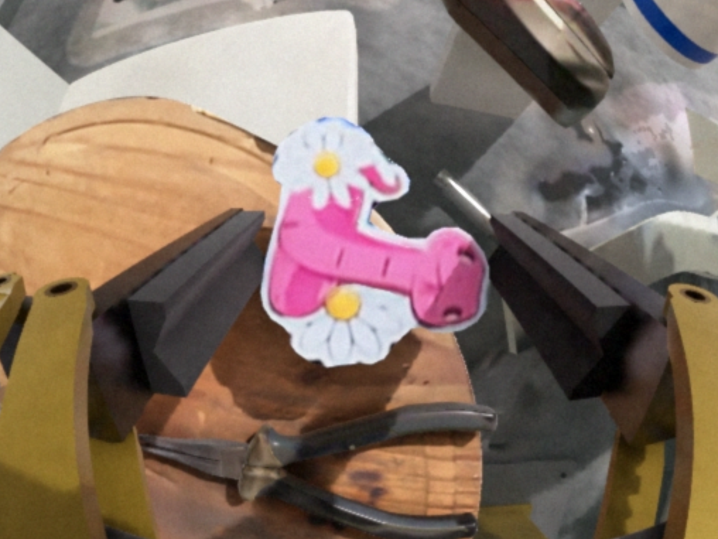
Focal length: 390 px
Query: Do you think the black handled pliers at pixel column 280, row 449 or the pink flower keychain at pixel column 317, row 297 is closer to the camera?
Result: the pink flower keychain
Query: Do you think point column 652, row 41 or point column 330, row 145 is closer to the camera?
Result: point column 330, row 145
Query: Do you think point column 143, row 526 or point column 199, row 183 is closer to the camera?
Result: point column 143, row 526
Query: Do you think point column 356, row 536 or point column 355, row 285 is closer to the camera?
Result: point column 355, row 285
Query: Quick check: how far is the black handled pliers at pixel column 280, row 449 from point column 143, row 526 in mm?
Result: 106 millimeters
